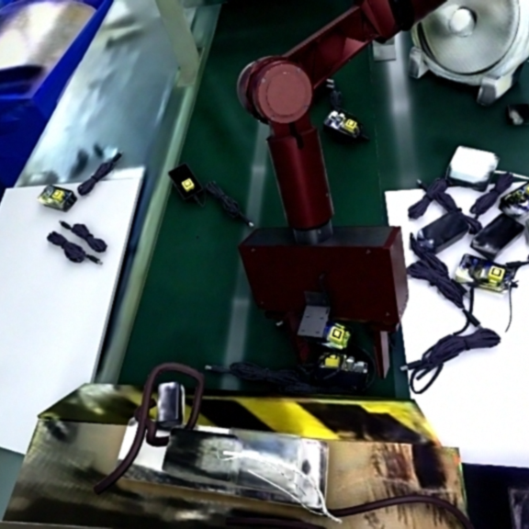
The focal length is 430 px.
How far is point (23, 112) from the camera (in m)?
1.301
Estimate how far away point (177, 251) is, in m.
0.763
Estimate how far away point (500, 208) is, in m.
0.680
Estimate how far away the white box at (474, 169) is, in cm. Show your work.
True size: about 6.7 cm
Opposite edges: (450, 162), (492, 174)
Size in pixels = sqrt((492 - 450)^2 + (174 - 162)^2) = 44 px
Depth = focal length * true size / size in pixels = 430 * 6.7 / 44 = 65.5 cm
